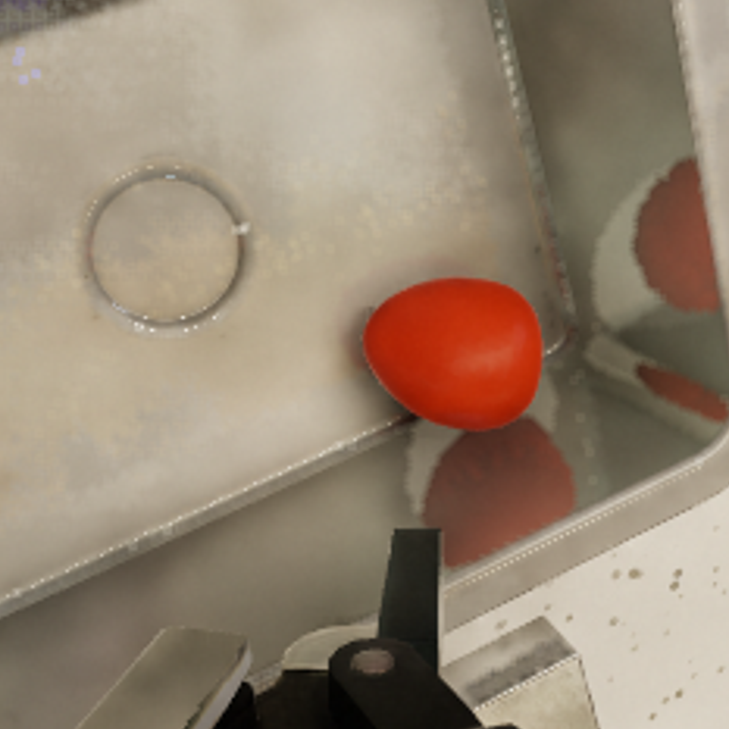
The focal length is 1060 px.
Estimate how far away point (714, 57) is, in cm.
23.2
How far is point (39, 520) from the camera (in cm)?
27.8
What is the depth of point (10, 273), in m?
0.256
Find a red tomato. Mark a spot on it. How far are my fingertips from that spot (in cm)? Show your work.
Where the fingertips would meet: at (633, 558), depth ≈ 16.6 cm
Red tomato: at (411, 345), depth ≈ 27.5 cm
Forward = object depth - fingertip depth = 27.5 - 16.6 = 10.9 cm
Right of the fingertips ≈ -3.8 cm
Down from the fingertips ≈ -3.9 cm
Straight-line distance = √(forward² + right² + down²) = √(10.9² + (-3.8)² + (-3.9)²) = 12.2 cm
